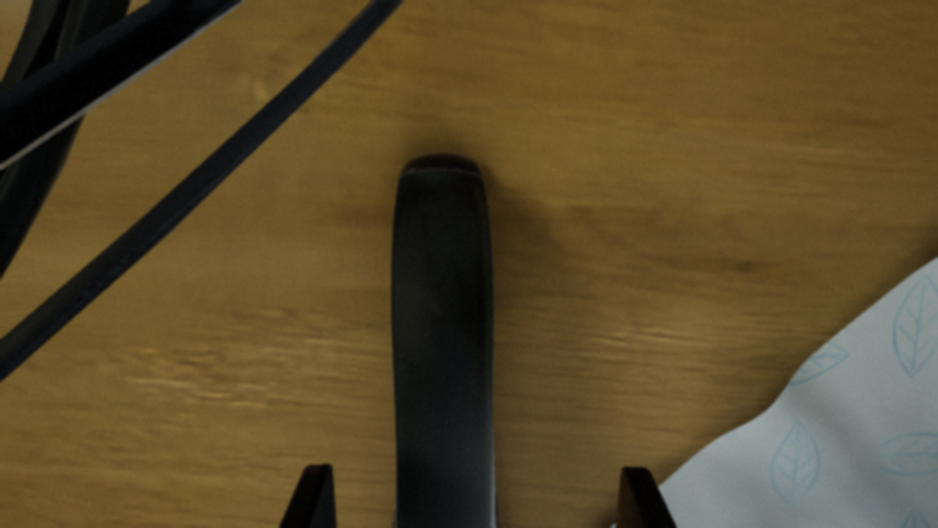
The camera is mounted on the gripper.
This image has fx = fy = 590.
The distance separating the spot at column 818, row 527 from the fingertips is 16.6 cm.
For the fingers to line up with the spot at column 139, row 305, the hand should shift 11.7 cm to the left.
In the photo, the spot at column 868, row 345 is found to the right of the gripper.
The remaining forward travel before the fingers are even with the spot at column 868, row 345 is 6.9 cm.
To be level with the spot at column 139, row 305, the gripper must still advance 6.5 cm.
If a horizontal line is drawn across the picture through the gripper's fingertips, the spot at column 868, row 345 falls above it.
